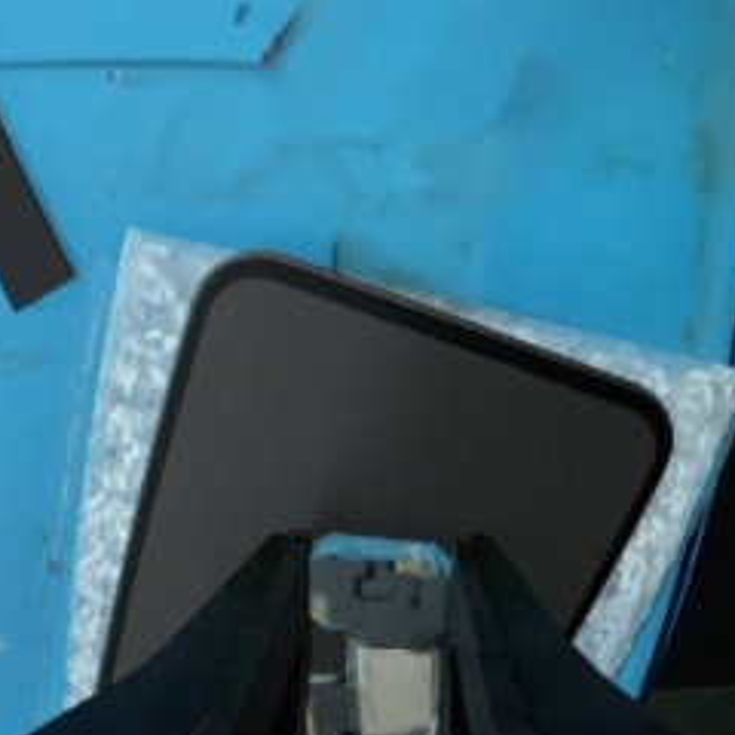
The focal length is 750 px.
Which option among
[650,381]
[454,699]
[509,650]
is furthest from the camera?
[650,381]

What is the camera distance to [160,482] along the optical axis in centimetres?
10.5

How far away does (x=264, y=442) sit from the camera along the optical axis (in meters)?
0.10

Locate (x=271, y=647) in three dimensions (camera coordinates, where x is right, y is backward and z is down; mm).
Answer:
(-9, -64, 25)

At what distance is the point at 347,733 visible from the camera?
4.03 inches

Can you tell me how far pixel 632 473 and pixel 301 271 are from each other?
2.15 inches

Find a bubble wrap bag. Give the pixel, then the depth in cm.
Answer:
(142, 283), 9.9 cm

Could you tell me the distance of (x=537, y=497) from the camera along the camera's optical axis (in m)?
0.10

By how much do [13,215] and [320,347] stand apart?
5.1 cm

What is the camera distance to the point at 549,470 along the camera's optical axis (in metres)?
0.10

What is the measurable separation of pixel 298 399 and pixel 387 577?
27 millimetres

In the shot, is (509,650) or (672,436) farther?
(672,436)

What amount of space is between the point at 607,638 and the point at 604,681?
2.63 inches

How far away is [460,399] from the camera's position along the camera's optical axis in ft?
0.33

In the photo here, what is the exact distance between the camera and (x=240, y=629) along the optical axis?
6.6cm

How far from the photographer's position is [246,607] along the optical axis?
0.233ft

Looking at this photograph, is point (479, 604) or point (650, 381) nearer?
point (479, 604)

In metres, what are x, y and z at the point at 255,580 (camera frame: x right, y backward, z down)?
(-0.012, -0.078, 0.023)
